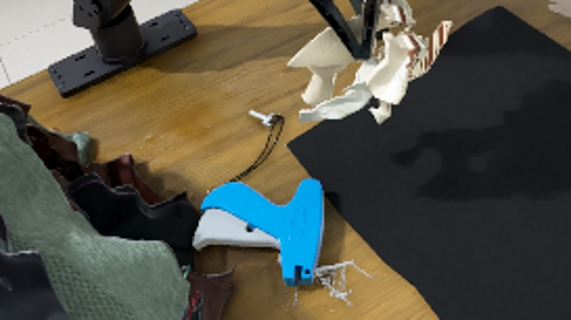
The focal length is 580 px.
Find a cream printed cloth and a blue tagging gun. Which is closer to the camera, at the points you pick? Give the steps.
Cream printed cloth: pixel (392, 76), depth ≈ 46.7 cm
Blue tagging gun: pixel (247, 208), depth ≈ 56.1 cm
Depths: 46.7 < 56.1
Closer to the camera: cream printed cloth
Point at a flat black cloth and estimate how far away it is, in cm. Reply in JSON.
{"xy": [542, 226], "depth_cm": 52.9}
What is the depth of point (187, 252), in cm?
54.8
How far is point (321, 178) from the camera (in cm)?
60.1
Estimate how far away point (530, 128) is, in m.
0.609
